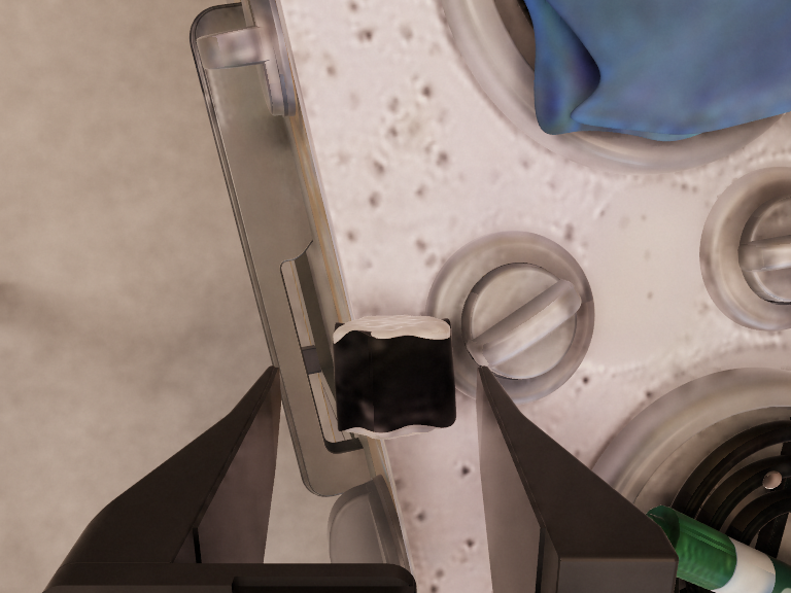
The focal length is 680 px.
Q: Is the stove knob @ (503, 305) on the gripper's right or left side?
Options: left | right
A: right
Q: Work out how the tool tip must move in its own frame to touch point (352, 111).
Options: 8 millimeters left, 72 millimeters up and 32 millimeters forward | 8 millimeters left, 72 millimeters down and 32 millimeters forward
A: 8 millimeters left, 72 millimeters up and 32 millimeters forward
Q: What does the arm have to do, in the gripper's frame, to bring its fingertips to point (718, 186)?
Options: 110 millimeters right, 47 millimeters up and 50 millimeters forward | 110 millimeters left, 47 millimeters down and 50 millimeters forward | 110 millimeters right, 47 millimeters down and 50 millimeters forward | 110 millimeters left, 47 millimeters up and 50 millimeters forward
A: 110 millimeters right, 47 millimeters up and 50 millimeters forward
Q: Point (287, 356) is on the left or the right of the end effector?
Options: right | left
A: left
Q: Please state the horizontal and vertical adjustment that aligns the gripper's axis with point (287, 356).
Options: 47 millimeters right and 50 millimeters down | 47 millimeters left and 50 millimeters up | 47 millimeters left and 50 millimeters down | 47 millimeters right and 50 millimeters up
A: 47 millimeters left and 50 millimeters down
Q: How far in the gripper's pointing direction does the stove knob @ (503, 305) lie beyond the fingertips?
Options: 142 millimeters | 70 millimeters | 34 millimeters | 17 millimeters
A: 17 millimeters
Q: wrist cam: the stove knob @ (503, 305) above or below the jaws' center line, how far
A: 18 millimeters up
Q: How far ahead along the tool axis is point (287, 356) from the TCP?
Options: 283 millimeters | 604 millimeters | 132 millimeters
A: 132 millimeters
